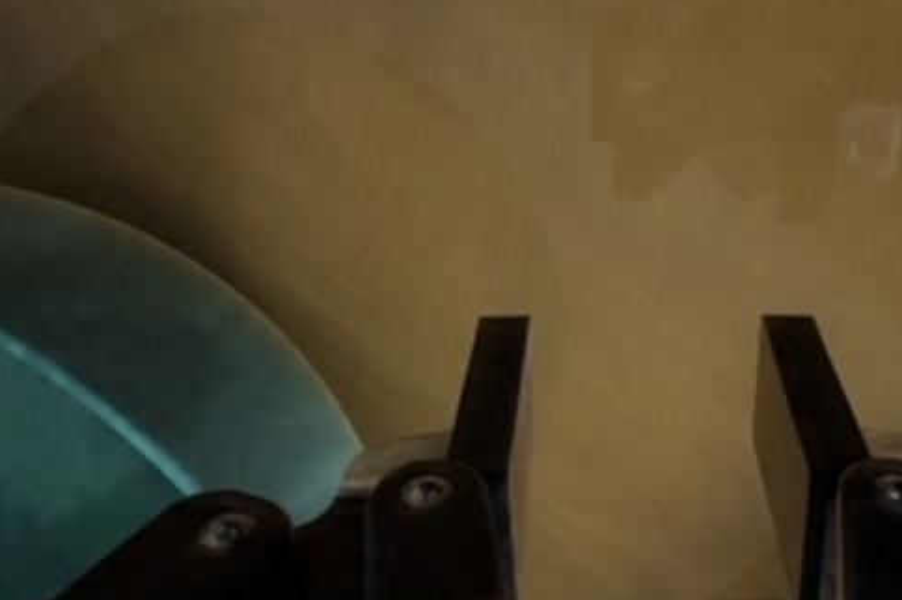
Operator: the point at <504, 276> less than 2.4 centimeters from the end effector fingertips
[A] Yes
[B] No
Robot: B
Operator: Measure the sideways offset of the point at <483, 30> from the jaws.
[A] right 2.6 centimeters
[B] left 2.6 centimeters
Robot: B
Operator: Estimate how much forward motion is left before the fingertips draw even with the point at <483, 30>.
[A] 5.2 centimeters
[B] 3.7 centimeters
Robot: A
Operator: How far is the point at <483, 30> from the tool's pointing line, up or down, in the wrist camera image?
[A] up 3.7 centimeters
[B] down 3.7 centimeters
Robot: A
